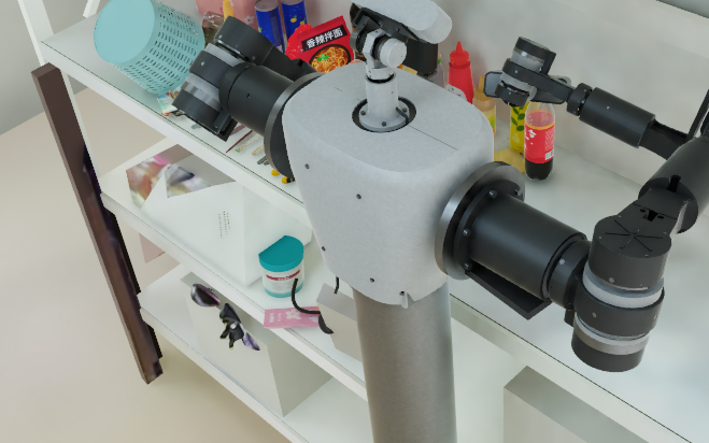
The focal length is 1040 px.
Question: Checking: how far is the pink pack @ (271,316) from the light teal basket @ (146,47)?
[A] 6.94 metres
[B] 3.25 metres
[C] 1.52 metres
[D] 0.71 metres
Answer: D

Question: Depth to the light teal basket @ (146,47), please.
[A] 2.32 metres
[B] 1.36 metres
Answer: A

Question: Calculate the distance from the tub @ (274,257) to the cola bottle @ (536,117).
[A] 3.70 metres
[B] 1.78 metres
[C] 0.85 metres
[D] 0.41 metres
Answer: C

